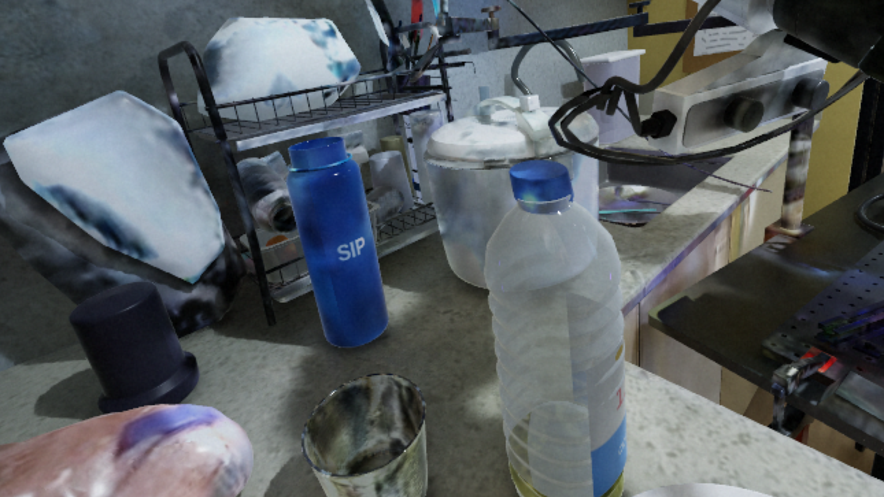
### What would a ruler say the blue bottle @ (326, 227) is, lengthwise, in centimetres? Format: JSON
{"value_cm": 27.7}

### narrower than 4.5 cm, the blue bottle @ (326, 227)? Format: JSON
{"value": false}

